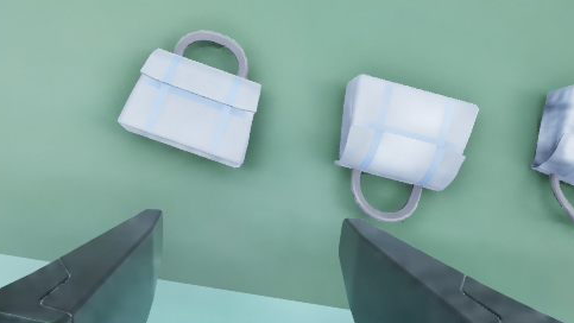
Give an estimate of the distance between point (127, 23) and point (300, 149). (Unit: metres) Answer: 0.083 metres
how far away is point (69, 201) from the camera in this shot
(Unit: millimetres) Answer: 162 millimetres
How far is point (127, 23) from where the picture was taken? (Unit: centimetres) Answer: 17.1 centimetres
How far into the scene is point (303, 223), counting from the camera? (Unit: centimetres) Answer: 17.7 centimetres
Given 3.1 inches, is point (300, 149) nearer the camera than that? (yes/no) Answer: no
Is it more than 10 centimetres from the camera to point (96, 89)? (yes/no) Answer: yes
